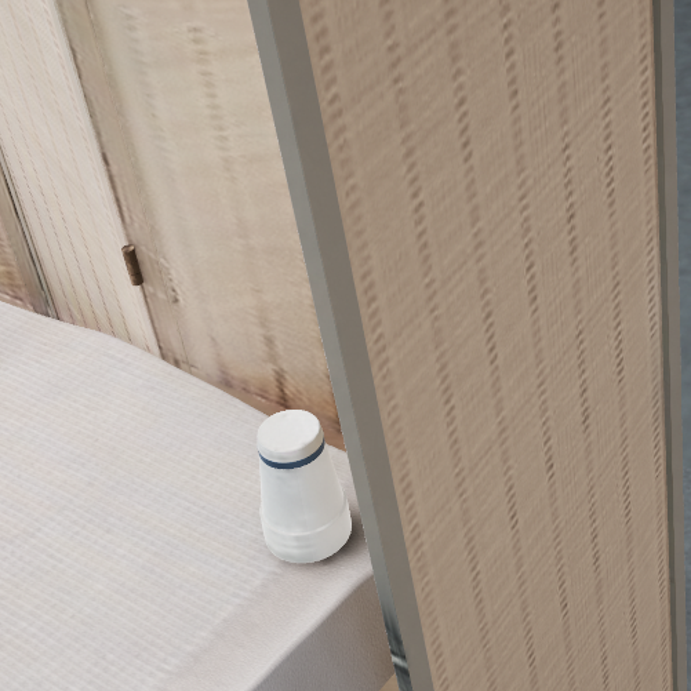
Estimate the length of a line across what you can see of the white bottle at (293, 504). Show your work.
True span ≈ 7.4 cm
Endpoints: (259, 512), (346, 493)
Apparent span = √((346 - 259)² + (512 - 493)²) = 89 px
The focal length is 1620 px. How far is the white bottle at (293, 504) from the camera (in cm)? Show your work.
Depth = focal length × true span / apparent span = 1620 × 7.4 / 89 = 134.7 cm
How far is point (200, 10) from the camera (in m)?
1.374
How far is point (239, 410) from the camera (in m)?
1.518
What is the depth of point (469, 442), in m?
1.231
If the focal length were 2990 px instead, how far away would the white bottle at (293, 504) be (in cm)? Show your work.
Depth = focal length × true span / apparent span = 2990 × 7.4 / 89 = 248.6 cm
